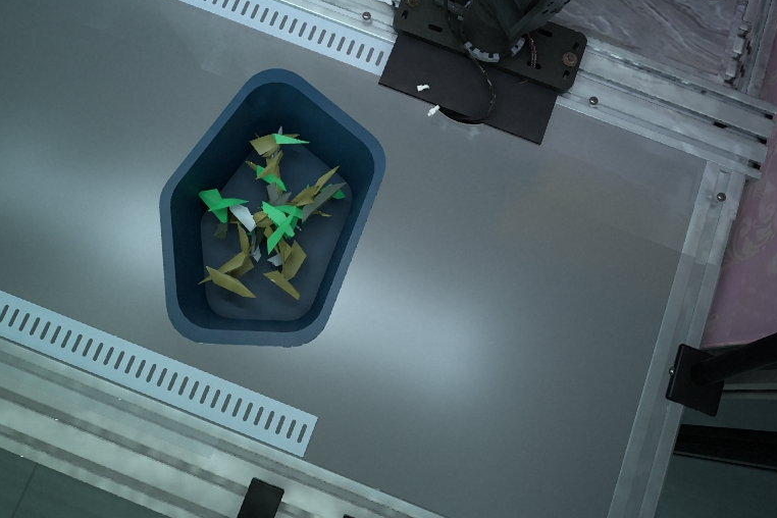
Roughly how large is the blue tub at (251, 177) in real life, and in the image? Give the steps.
Physical size ≈ 24.9 cm
Edge pixels: (210, 344), (311, 84)
Size in the image = √((311 − 210)² + (344 − 84)²) = 279 px
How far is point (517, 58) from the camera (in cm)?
76.7
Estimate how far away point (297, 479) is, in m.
0.687
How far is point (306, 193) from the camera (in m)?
0.680
